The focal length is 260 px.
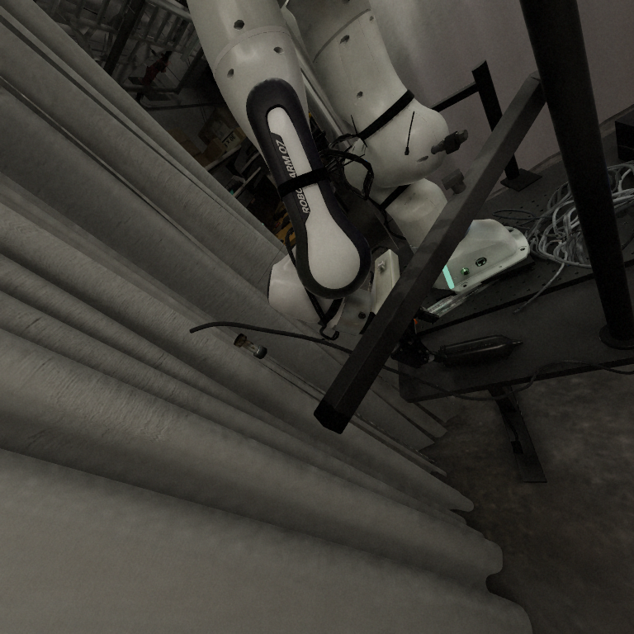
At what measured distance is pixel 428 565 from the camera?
710 millimetres

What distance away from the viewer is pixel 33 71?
1.681 ft

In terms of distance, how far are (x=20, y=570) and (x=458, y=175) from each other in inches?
19.90

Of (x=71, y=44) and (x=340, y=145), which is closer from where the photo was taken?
(x=71, y=44)

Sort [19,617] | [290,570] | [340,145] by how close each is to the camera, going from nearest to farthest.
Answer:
[19,617]
[290,570]
[340,145]

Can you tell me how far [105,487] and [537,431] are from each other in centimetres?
141.7

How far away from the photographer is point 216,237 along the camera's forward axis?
28.37 inches

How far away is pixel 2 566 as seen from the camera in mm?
214

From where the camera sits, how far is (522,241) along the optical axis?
0.572 m

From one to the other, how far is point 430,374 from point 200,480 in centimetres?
49.5

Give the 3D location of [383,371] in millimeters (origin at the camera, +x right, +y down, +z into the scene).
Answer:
(280, 228, 1082)

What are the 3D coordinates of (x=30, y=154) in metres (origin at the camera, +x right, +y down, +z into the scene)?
(-0.591, -0.335, 0.530)

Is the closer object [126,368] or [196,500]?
[126,368]

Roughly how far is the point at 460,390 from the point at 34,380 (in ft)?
2.120

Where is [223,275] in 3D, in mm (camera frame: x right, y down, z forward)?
(-254, -113, 694)

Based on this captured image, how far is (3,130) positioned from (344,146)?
1902 millimetres

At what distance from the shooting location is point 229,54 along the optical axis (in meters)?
0.291

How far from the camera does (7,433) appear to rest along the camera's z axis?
289mm

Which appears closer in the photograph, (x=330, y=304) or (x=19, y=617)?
(x=19, y=617)

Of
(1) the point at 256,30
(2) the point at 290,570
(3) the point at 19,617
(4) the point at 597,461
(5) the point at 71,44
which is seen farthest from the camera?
(4) the point at 597,461

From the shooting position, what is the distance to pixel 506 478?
1.037 metres

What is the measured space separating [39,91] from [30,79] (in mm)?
19

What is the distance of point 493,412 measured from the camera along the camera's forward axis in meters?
1.206
